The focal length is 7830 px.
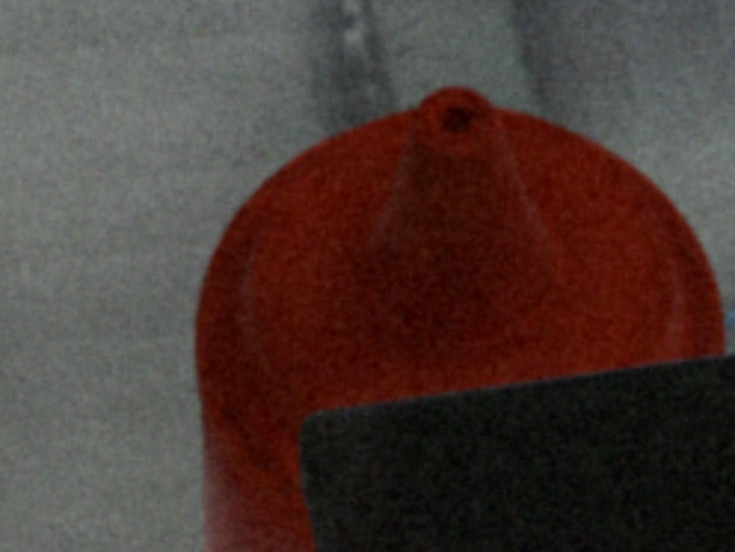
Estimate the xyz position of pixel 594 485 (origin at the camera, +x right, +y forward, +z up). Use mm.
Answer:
(5, 190, -5)

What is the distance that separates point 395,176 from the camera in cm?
51.5

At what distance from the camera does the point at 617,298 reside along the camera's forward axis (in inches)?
20.09

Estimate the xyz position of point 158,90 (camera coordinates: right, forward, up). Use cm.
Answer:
(-1.7, 63.5, 1.5)

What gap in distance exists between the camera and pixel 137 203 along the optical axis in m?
0.629

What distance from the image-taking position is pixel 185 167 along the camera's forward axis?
0.631 meters

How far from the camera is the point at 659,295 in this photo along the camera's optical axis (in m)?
0.511

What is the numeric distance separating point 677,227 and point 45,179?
0.389ft

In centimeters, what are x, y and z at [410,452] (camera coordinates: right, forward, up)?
(0.1, 19.1, -0.4)

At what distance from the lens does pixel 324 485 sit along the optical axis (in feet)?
0.624

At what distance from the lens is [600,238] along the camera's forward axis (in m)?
0.513

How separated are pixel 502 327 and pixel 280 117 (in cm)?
12.8

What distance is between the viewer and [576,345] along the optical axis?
1.667 feet

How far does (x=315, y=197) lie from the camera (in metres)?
0.515
